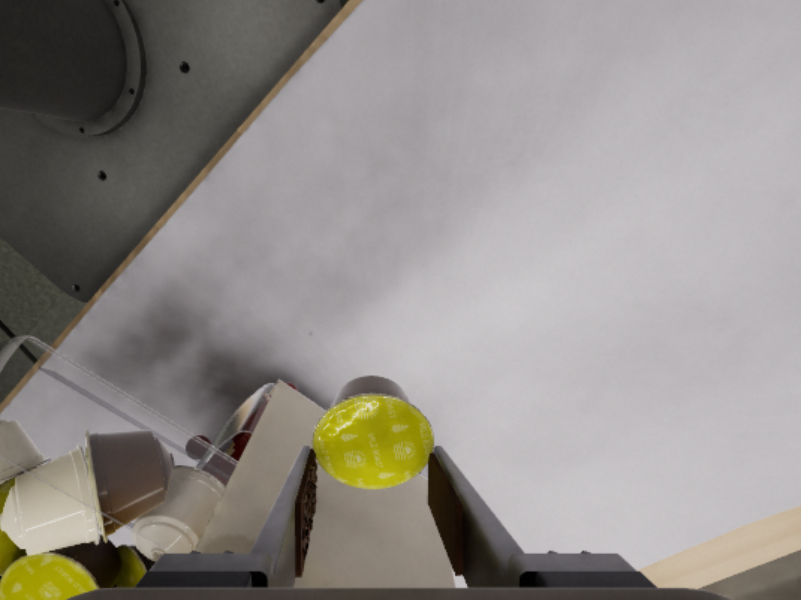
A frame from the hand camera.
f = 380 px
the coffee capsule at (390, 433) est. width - 0.05 m
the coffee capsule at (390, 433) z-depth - 0.16 m
